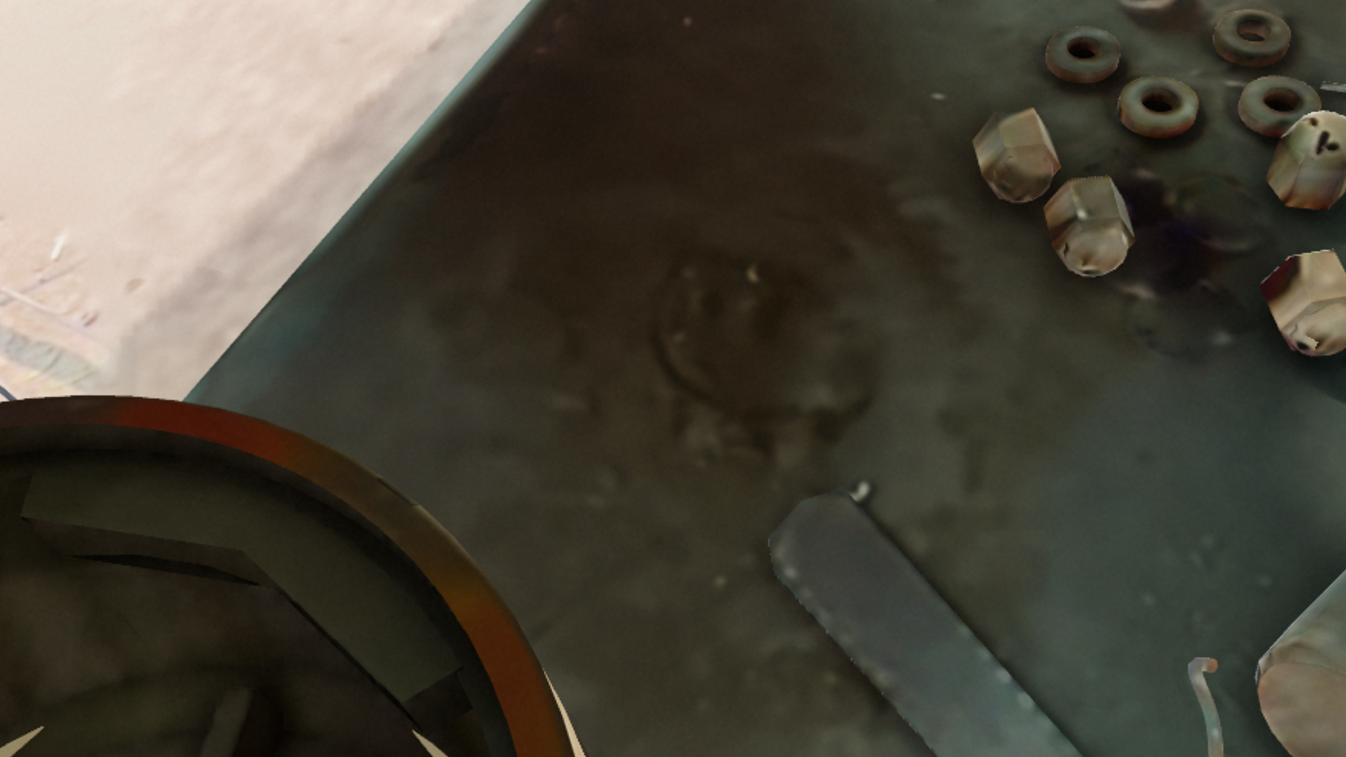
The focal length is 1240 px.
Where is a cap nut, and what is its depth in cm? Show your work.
Location: (1086, 241)
Opposite edges: (1075, 179), (1103, 274)
Apparent size = √((1103 − 1075)² + (274 − 179)²) = 99 px
Actual size ≈ 2.3 cm
Distance = focal length × actual size / apparent size = 1240 × 2.3 / 99 = 28.8 cm
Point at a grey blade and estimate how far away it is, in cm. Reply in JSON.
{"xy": [914, 616], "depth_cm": 24.8}
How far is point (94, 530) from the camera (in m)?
0.142
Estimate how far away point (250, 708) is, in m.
0.170
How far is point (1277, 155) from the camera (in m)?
0.299
